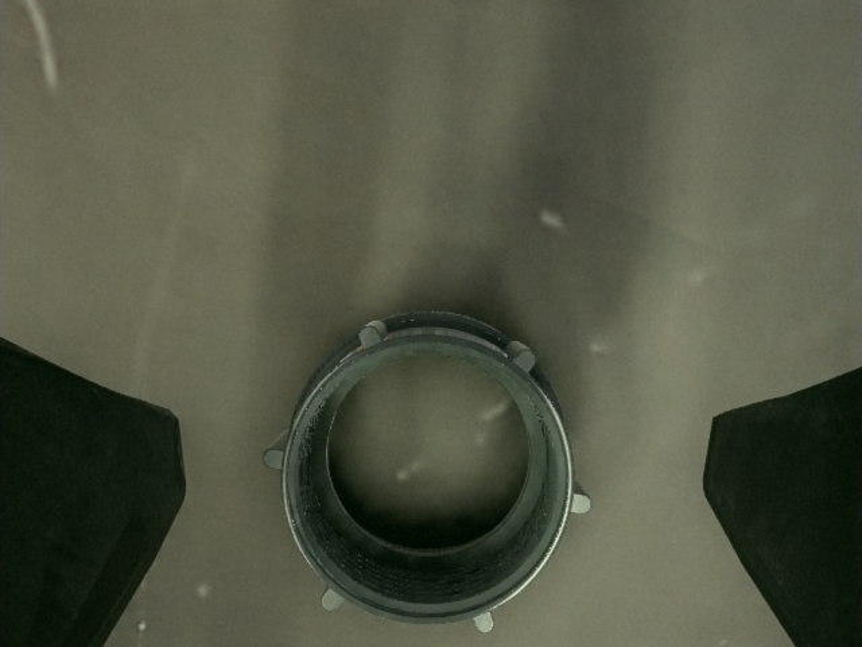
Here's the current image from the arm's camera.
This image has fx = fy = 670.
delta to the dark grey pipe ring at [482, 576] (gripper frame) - 0.3 in right, then 1.7 in down, then 0.4 in forward
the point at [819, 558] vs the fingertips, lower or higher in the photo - lower
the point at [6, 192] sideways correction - 3.7 in left
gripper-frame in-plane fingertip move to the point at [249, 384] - 1.7 in left, then 0.9 in down
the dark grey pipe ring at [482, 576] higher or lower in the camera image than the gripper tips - lower
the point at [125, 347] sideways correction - 2.7 in left
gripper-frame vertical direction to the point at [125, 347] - down
